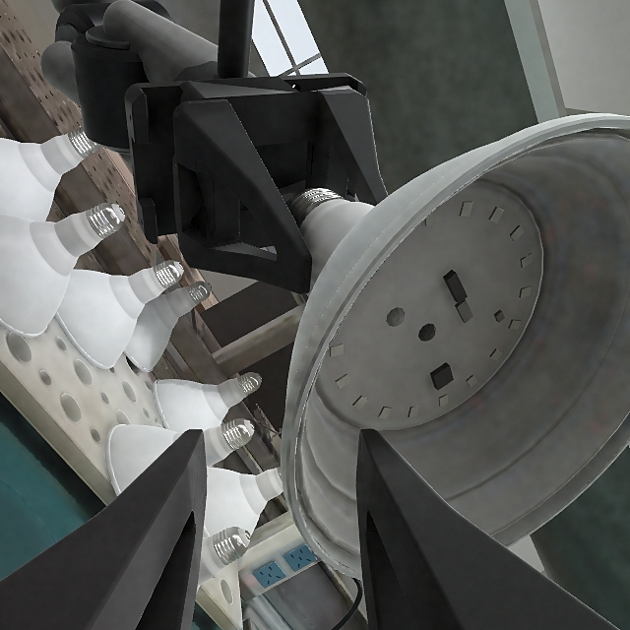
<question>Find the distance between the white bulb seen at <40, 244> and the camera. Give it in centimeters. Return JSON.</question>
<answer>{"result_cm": 49.2}</answer>
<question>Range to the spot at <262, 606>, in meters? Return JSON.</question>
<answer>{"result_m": 0.847}</answer>
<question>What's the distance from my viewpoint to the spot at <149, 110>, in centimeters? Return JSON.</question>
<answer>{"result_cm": 23.4}</answer>
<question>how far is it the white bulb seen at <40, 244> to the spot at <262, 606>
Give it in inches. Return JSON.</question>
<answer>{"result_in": 24.0}</answer>
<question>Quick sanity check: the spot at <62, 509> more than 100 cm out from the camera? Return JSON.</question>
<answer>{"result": false}</answer>
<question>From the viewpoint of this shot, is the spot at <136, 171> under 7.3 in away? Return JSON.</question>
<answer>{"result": false}</answer>
